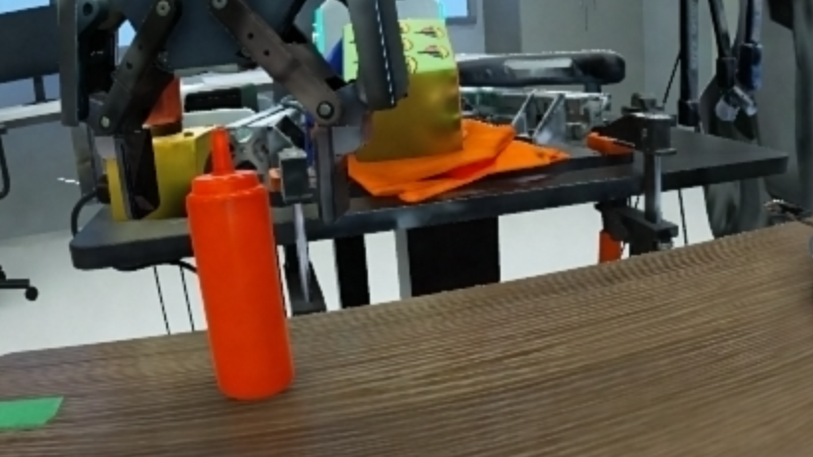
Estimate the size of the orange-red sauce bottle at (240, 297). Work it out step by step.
Real size ≈ 11.3 cm
Edge pixels: (216, 129), (256, 399)
Size in the image = sqrt((256 - 216)^2 + (399 - 129)^2) = 273 px
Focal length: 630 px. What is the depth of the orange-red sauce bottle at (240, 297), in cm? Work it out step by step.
Distance = focal length * real size / size in the image = 630 * 11.3 / 273 = 26.1 cm
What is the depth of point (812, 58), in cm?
67.9
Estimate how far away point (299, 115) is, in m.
0.593
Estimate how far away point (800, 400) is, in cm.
21.4
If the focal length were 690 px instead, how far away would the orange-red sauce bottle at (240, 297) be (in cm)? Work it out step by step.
Distance = focal length * real size / size in the image = 690 * 11.3 / 273 = 28.6 cm
